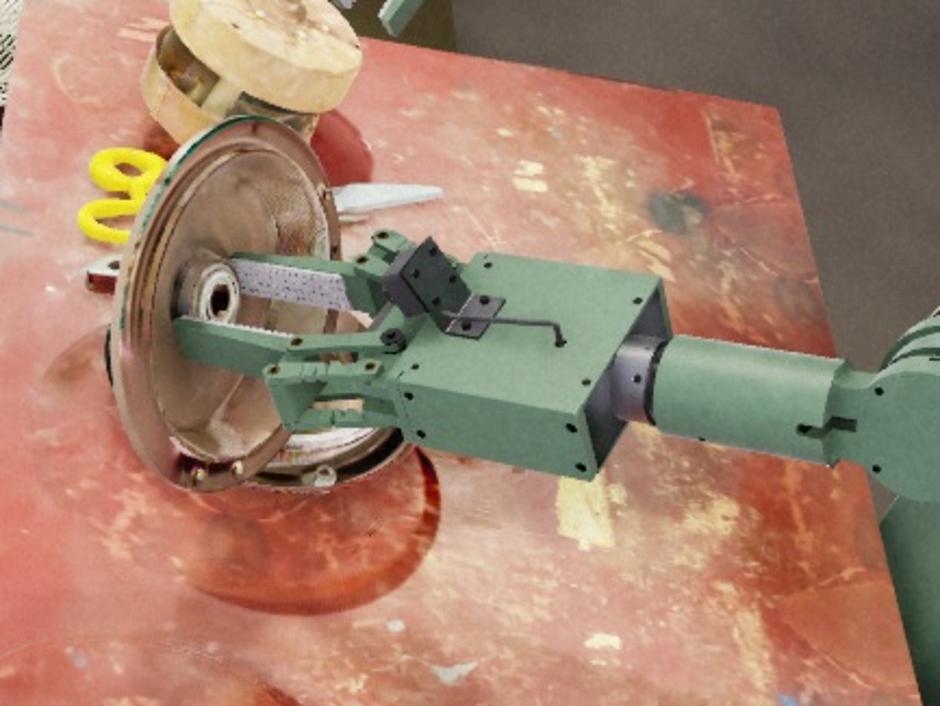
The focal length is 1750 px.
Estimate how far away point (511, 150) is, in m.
1.301
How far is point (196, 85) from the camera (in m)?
1.152
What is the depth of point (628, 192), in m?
1.297
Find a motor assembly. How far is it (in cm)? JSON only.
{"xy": [265, 40], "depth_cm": 113.4}
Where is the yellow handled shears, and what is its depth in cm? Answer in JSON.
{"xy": [137, 185], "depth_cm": 114.7}
